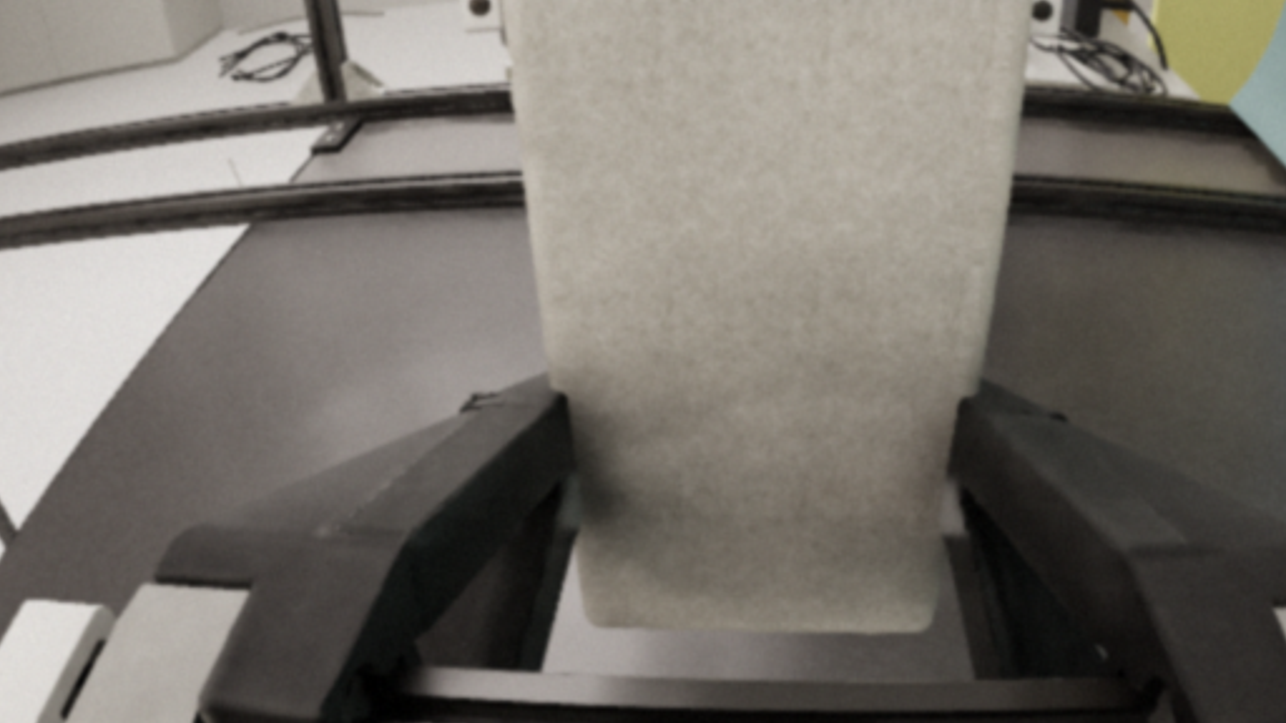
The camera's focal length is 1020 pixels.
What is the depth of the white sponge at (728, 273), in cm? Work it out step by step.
Actual size ≈ 5.7 cm
Edges: (535, 270), (997, 279)
Size in pixels = √((997 - 535)² + (279 - 270)²) = 462 px
Depth = focal length × actual size / size in pixels = 1020 × 5.7 / 462 = 12.6 cm
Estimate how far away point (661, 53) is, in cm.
10.3
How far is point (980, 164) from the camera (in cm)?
10.9
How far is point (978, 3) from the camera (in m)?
0.10
